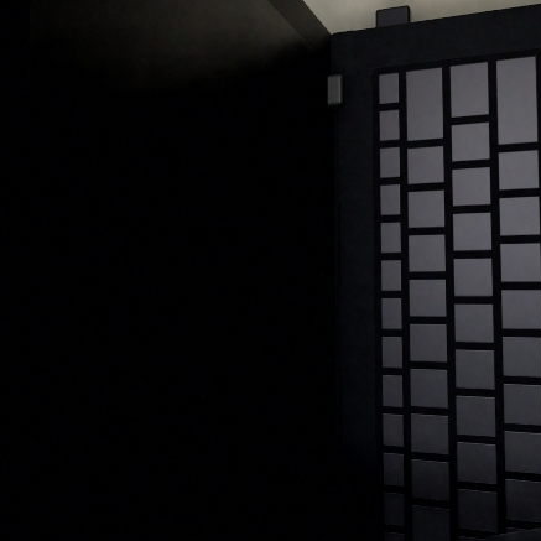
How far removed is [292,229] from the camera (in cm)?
24.1

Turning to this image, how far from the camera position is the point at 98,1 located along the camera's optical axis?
138mm

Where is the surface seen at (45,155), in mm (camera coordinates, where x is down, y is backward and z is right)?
(-21, -123, -41)

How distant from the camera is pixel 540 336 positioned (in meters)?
0.254

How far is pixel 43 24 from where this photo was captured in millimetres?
123

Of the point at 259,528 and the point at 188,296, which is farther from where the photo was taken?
the point at 259,528

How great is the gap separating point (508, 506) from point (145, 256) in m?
0.183

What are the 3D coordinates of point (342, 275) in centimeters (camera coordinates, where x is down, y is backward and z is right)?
(0.2, -28.4, 3.1)

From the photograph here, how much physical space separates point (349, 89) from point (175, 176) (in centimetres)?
14.4

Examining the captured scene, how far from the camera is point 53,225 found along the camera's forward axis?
125mm

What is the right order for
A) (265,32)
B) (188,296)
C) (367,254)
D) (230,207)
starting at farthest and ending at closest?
1. (367,254)
2. (265,32)
3. (230,207)
4. (188,296)

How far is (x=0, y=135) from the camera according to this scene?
0.113 meters

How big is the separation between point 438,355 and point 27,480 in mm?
185

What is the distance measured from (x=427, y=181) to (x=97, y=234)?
0.170 metres

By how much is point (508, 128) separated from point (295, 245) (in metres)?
0.098

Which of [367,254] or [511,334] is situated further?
[367,254]

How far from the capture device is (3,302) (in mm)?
113

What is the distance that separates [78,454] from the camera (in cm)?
13.1

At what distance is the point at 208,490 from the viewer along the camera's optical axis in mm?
179

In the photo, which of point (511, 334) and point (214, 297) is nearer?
point (214, 297)

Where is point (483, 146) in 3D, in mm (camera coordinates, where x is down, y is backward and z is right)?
(-49, -263, 85)

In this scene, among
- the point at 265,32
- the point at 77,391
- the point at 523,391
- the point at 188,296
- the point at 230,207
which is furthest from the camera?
the point at 523,391

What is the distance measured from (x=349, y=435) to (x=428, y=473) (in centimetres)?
3.5
